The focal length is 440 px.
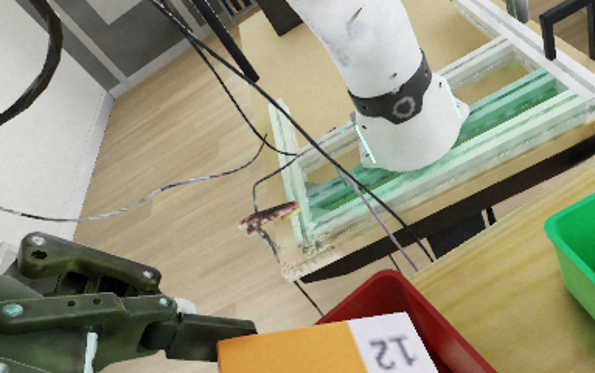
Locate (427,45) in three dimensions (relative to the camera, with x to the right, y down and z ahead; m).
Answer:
(0.285, -0.303, 0.970)

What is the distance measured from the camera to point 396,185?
69.5cm

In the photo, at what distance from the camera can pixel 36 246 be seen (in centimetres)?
18.1

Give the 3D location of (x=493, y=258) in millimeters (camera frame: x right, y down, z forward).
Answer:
(160, 60, 352)

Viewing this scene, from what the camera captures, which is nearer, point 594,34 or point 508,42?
point 594,34

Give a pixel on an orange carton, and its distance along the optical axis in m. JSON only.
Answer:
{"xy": [387, 362], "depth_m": 0.194}

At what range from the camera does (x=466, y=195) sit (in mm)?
692

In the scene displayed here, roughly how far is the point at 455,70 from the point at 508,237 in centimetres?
52.0

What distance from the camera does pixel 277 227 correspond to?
0.829 meters

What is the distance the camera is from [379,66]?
0.572 m

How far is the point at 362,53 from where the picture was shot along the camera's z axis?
22.08 inches

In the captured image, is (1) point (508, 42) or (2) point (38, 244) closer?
(2) point (38, 244)

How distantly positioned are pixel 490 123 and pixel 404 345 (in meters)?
0.596

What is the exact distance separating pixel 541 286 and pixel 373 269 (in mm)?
1263

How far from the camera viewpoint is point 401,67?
58.1 centimetres

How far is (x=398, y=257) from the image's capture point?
1.539m

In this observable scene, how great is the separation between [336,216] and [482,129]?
0.275 metres

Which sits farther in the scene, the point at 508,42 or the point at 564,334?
the point at 508,42
